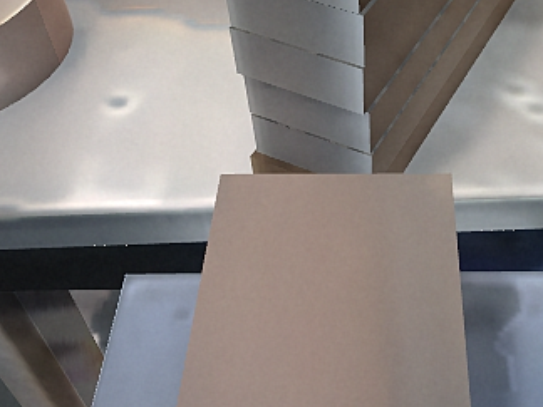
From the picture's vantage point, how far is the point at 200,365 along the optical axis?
0.13 meters

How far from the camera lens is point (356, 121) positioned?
0.784 feet

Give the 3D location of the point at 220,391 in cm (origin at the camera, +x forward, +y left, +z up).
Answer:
(12.2, 0.8, -2.9)

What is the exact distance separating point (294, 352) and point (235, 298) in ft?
0.05

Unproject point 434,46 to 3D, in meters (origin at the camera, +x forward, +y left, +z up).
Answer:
(0.268, -0.058, 0.055)

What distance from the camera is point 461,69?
12.21 inches

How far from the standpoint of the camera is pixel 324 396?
0.392 ft

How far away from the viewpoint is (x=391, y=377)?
0.12 meters

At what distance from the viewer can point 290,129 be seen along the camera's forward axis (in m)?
0.26

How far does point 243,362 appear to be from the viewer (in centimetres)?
12.5

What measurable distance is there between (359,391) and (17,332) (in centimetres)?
36.7

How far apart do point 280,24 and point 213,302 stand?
0.12m

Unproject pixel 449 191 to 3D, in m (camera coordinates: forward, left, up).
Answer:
(0.145, -0.034, 0.002)

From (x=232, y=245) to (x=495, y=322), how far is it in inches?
4.02

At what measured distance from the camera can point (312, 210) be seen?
0.14 m

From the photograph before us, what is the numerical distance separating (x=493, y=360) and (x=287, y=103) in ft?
0.34

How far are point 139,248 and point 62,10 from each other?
0.363ft

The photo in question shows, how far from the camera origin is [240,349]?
0.417ft
